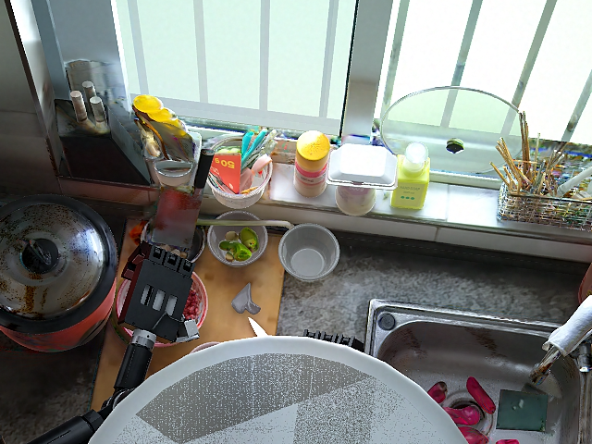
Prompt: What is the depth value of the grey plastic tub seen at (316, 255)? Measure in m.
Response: 2.98

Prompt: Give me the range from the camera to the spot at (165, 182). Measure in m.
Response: 2.83

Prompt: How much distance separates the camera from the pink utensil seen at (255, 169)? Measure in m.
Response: 2.82

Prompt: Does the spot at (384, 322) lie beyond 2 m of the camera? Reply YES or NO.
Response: YES.

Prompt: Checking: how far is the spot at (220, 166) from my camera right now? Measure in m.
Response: 2.81

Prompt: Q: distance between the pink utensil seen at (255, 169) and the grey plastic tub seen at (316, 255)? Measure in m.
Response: 0.26

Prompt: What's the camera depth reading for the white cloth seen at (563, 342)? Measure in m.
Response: 2.53

